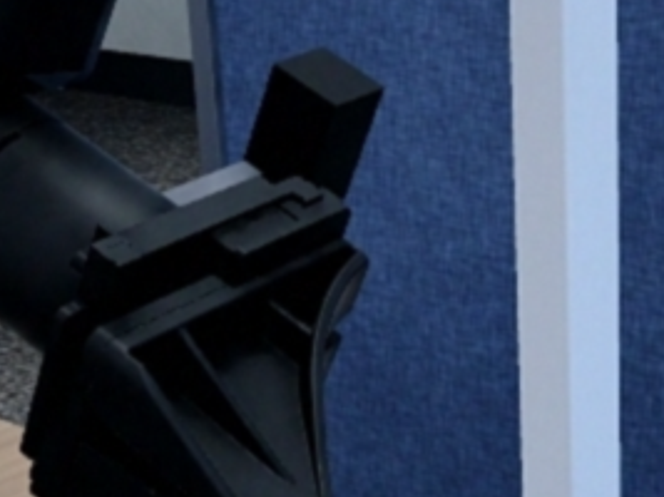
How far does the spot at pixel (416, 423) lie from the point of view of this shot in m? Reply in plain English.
The camera is 1.53 m from the spot at pixel (416, 423).
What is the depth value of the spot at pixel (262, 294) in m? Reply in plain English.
Roughly 0.50 m from the viewpoint.
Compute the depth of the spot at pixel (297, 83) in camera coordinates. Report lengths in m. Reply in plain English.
I'd estimate 0.56 m.
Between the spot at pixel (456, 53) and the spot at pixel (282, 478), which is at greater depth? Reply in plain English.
The spot at pixel (456, 53) sits farther back.
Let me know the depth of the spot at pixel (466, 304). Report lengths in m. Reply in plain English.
1.45 m or so.
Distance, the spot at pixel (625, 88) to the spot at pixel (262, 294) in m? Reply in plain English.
~0.84 m
